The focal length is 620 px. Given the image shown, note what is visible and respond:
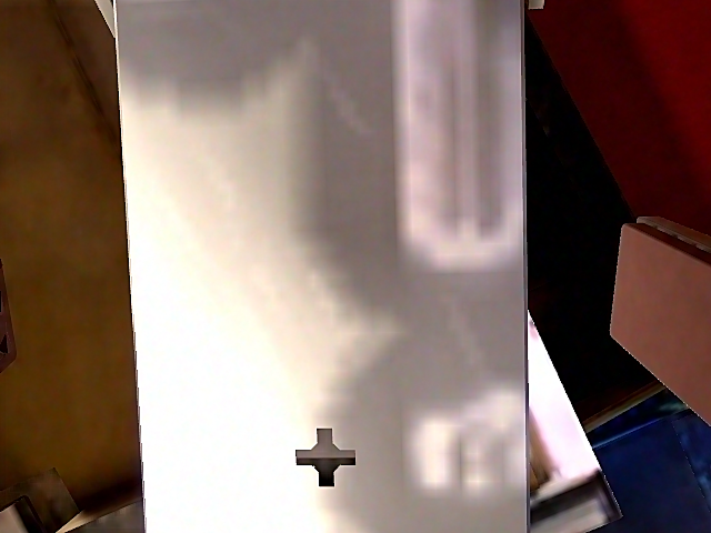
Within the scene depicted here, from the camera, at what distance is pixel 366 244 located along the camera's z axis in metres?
0.140

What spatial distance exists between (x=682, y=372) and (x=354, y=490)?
0.280 ft

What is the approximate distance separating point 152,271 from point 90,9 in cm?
22.1

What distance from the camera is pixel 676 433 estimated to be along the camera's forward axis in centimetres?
40.4

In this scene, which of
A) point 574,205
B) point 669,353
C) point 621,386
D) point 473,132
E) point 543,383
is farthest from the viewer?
point 574,205

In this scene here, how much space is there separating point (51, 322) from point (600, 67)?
0.512m

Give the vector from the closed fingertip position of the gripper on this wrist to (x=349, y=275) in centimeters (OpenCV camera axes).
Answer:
(0.4, -0.2, 4.3)

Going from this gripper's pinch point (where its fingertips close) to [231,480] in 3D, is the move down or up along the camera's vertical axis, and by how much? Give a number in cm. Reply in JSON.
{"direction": "down", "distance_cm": 4.7}

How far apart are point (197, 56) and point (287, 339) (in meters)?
0.068

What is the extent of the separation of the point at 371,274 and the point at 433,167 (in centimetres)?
2.8

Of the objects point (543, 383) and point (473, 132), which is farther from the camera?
point (543, 383)

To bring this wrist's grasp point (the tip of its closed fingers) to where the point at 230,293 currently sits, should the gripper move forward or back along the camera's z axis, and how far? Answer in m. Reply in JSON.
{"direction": "forward", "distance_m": 0.046}

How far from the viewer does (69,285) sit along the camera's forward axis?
0.311 metres

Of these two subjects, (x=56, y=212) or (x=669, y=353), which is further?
(x=56, y=212)

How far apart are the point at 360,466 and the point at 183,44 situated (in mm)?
105

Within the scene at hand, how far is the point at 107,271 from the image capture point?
1.015 ft

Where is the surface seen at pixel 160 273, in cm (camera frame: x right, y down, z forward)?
(-4.6, 0.2, 14.4)

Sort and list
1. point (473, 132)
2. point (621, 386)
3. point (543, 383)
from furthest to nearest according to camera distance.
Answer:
point (621, 386), point (543, 383), point (473, 132)

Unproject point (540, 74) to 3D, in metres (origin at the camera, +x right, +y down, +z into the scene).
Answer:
(0.214, -0.221, 0.713)

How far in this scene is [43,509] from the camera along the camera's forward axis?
32.2 cm

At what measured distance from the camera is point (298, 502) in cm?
14.6

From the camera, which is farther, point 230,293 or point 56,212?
point 56,212

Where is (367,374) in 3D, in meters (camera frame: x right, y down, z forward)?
(0.003, 0.025, 0.142)

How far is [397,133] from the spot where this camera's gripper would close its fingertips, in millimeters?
54

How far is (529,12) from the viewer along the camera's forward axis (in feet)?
1.904

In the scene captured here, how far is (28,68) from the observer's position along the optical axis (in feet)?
1.011

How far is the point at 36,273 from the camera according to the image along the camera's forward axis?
0.313 meters
